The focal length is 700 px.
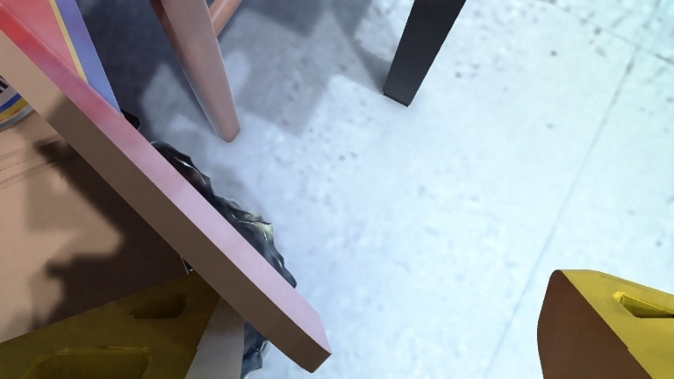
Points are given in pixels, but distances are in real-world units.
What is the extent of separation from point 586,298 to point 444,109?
0.885m

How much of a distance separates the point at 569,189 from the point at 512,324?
19.6 cm

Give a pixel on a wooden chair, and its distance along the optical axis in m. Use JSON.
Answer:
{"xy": [187, 39], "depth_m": 0.634}

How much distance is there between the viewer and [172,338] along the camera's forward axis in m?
0.071

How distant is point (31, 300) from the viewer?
172mm

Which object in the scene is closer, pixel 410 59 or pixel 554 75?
pixel 410 59

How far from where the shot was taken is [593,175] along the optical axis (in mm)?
942

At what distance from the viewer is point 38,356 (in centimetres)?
6.7

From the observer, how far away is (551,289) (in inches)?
3.55

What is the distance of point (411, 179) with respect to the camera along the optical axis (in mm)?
932

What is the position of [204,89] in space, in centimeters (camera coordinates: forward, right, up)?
(74.3, -14.2, 10.7)

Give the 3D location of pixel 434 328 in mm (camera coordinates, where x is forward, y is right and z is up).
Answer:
(905, 127, -181)

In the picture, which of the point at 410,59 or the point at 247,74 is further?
the point at 247,74

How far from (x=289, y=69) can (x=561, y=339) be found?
0.885m

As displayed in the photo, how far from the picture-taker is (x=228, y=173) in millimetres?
925

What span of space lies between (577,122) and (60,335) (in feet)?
3.140

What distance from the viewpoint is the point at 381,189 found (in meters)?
0.929

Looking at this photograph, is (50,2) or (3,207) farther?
(3,207)
